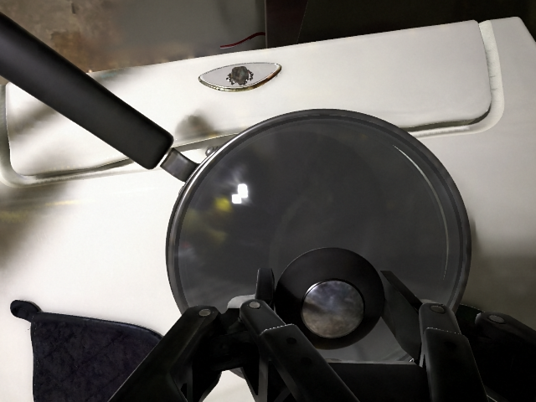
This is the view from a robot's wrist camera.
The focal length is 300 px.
If the hand keeps moving straight where it points, how far until the fingertips are level with the black pot located at (28, 61)? Use inches.
=> 0.7 in
Check the wrist cam and decide if the hand goes up or down to aim at the black pot located at (28, 61).
=> Up
is the black pot located at (28, 61) more right than the gripper fingers
=> No
